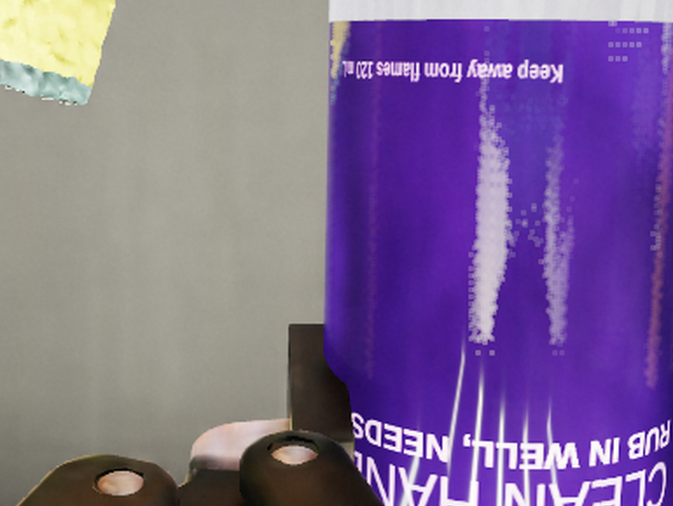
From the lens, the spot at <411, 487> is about six inches away.
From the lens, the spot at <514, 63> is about five inches away.
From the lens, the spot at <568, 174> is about five inches away.
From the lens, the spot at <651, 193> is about five inches away.
